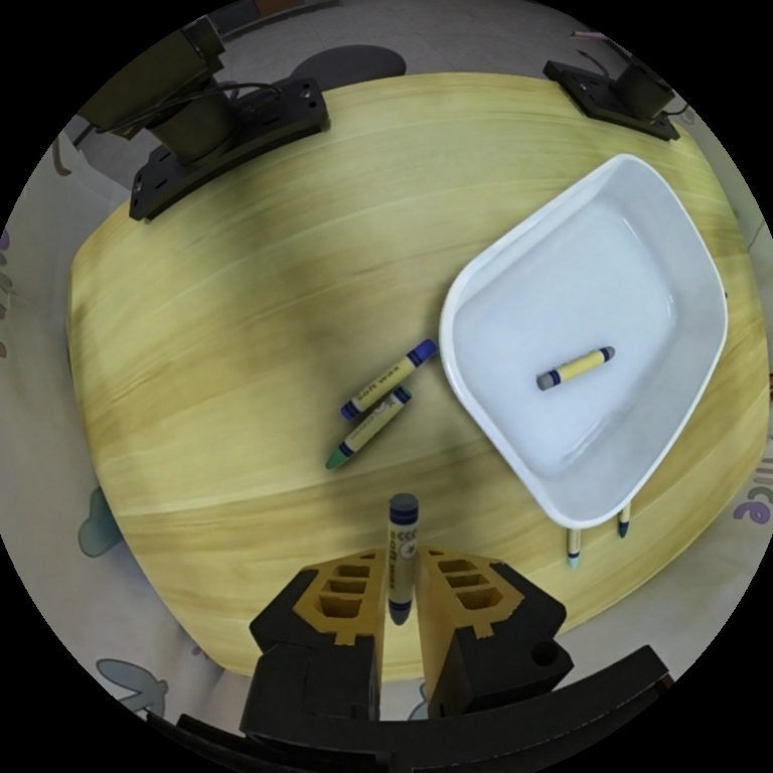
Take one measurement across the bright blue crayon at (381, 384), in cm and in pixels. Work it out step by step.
Physical size: about 6.9 cm
Edge pixels: (343, 416), (433, 343)
Size in the image = sqrt((433 - 343)^2 + (416 - 343)^2) = 116 px
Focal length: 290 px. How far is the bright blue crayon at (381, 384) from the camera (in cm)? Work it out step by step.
Depth = focal length * physical size / size in the image = 290 * 6.9 / 116 = 17.2 cm
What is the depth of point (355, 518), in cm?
18.5
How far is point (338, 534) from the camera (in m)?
0.187
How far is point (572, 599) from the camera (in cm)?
18.7
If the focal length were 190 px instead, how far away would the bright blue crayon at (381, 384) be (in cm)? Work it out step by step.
Depth = focal length * physical size / size in the image = 190 * 6.9 / 116 = 11.3 cm
